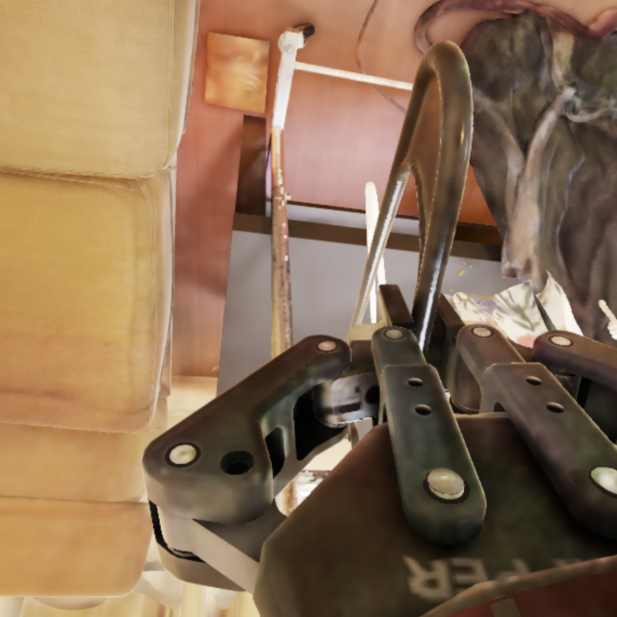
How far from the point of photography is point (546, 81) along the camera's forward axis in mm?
920

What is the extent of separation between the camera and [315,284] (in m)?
0.805

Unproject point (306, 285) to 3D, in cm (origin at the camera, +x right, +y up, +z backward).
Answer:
(-0.3, 3.9, -80.5)

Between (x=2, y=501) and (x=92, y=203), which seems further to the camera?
(x=2, y=501)

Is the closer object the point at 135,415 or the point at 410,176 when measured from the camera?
the point at 135,415

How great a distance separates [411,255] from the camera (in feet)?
2.542

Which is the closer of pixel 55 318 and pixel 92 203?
pixel 92 203

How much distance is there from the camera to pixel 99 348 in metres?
0.862

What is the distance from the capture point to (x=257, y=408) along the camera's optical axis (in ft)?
0.323

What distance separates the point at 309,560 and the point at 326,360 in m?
0.052

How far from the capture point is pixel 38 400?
3.171ft

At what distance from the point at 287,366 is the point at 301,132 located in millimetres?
1058

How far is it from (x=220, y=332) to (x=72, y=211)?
869 millimetres

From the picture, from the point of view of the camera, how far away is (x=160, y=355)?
3.035ft

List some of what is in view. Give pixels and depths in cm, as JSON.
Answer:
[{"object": "cream rope", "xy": [615, 330], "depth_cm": 61.3}, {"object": "orange-brown square", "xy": [234, 76], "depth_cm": 96.0}, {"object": "clothes rack", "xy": [282, 343], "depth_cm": 53.0}]

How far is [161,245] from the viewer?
0.761 m

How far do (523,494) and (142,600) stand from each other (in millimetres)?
1179

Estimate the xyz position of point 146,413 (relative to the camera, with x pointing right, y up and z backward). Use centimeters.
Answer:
(-34.3, -22.3, -102.5)
